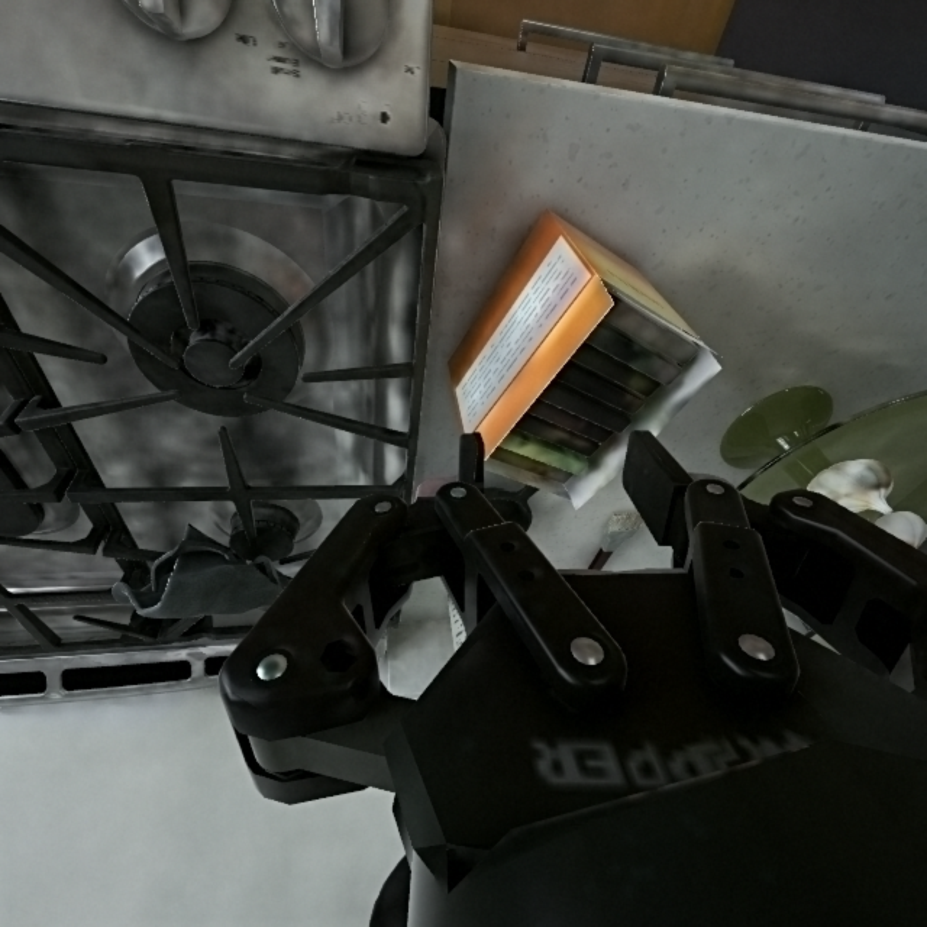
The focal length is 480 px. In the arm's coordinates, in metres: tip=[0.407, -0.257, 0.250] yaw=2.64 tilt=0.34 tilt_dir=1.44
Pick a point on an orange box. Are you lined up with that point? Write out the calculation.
Orange box: at (533, 310)
Spot straight below the gripper: (464, 227)
Error right in the picture ≈ 0.033 m
Error up in the picture ≈ -0.027 m
Picture right, in the arm's axes = (cos(yaw), sin(yaw)) = (cos(2.64), sin(2.64)) = (-0.877, 0.481)
Picture up, in the arm's axes = (-sin(yaw), cos(yaw)) = (-0.481, -0.877)
Move = error right × picture right + error up × picture up = 0.033 × (-0.877, 0.481) + (-0.027) × (-0.481, -0.877) = (-0.016, 0.040) m
Goal = tip + move = (0.407, -0.257) + (-0.016, 0.040) = (0.391, -0.217) m
Length of the move = √((-0.016)² + 0.040²) = 0.043 m
Lined up (within 0.02 m)? 0.043 ≥ 0.02, so no
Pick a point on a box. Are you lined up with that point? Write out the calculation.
Box: at (535, 464)
Spot straight below the gripper: (464, 227)
Error right in the picture ≈ 0.033 m
Error up in the picture ≈ -0.121 m
Picture right, in the arm's axes = (cos(yaw), sin(yaw)) = (cos(2.64), sin(2.64)) = (-0.877, 0.481)
Picture up, in the arm's axes = (-sin(yaw), cos(yaw)) = (-0.481, -0.877)
Move = error right × picture right + error up × picture up = 0.033 × (-0.877, 0.481) + (-0.121) × (-0.481, -0.877) = (0.029, 0.122) m
Goal = tip + move = (0.407, -0.257) + (0.029, 0.122) = (0.436, -0.135) m
Length of the move = √(0.029² + 0.122²) = 0.125 m
Lined up (within 0.02 m)? 0.125 ≥ 0.02, so no
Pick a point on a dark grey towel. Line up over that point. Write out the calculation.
Dark grey towel: at (210, 577)
Spot straight below the gripper: (464, 227)
Error right in the picture ≈ -0.229 m
Error up in the picture ≈ -0.229 m
Picture right, in the arm's axes = (cos(yaw), sin(yaw)) = (cos(2.64), sin(2.64)) = (-0.877, 0.481)
Picture up, in the arm's axes = (-sin(yaw), cos(yaw)) = (-0.481, -0.877)
Move = error right × picture right + error up × picture up = -0.229 × (-0.877, 0.481) + (-0.229) × (-0.481, -0.877) = (0.311, 0.091) m
Goal = tip + move = (0.407, -0.257) + (0.311, 0.091) = (0.718, -0.166) m
Length of the move = √(0.311² + 0.091²) = 0.324 m
Already lined up (within 0.02 m)? 0.324 ≥ 0.02, so no
